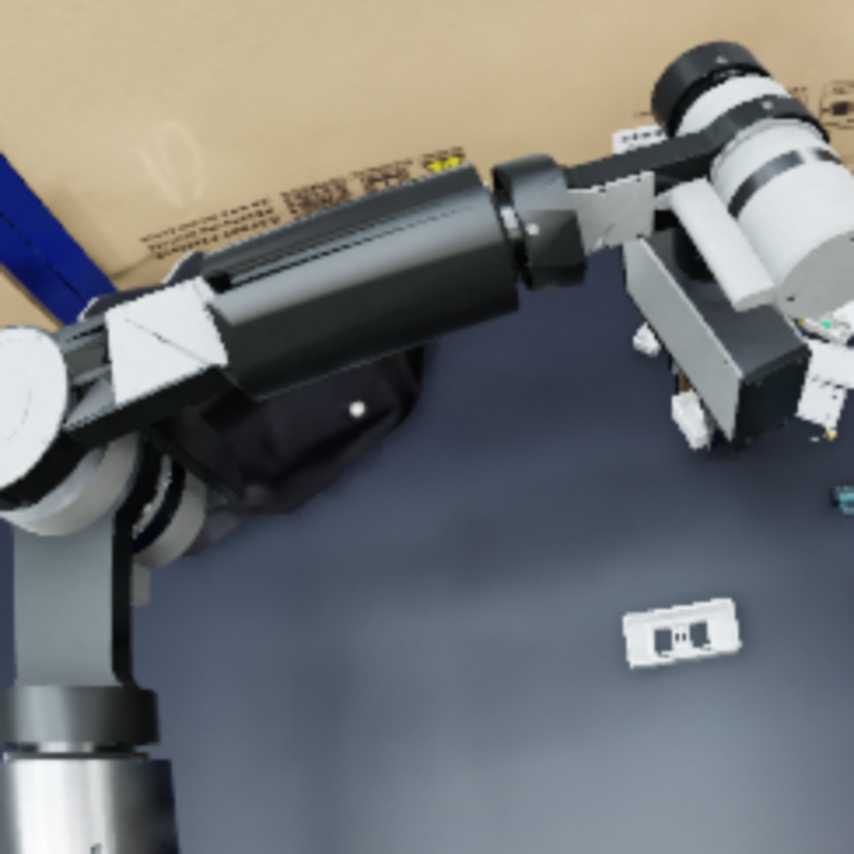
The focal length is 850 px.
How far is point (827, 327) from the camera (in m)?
0.657
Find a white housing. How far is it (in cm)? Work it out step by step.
Pixel: (719, 628)
Edges: (627, 643), (734, 625)
Span in the image = sqrt((734 - 627)^2 + (643 - 625)^2) = 109 px
Physical span: about 7.9 cm
Depth = focal length * physical span / span in the image = 850 * 7.9 / 109 = 61.6 cm
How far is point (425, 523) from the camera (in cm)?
67.1
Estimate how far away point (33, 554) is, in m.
0.347
